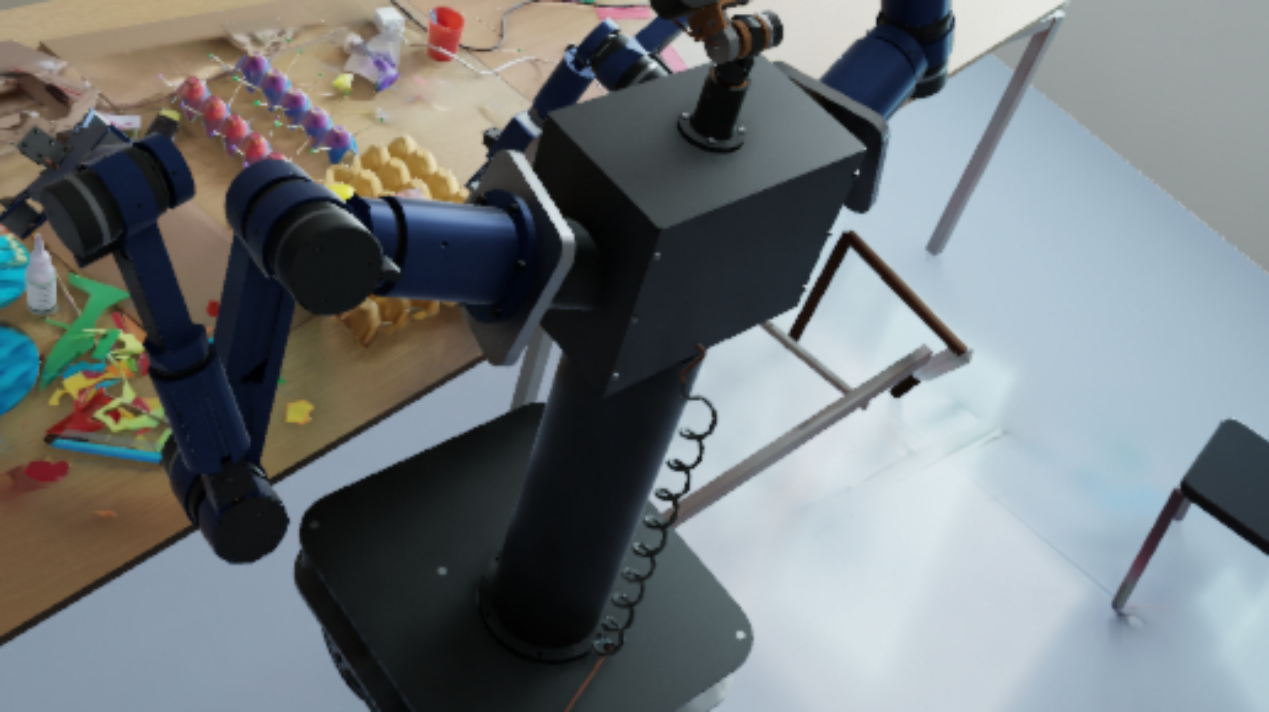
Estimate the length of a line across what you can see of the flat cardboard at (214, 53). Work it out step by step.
Actual span ≈ 39.2 cm
Edges: (81, 76), (335, 33)
Span in pixels = sqrt((335 - 81)^2 + (76 - 33)^2) = 258 px
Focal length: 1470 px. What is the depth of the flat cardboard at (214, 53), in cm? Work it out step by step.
Distance = focal length * actual span / span in pixels = 1470 * 39.2 / 258 = 223.3 cm
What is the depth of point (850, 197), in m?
1.715
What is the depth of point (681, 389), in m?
1.600
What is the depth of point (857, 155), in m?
1.523
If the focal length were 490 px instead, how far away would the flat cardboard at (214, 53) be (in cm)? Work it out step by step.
Distance = focal length * actual span / span in pixels = 490 * 39.2 / 258 = 74.4 cm
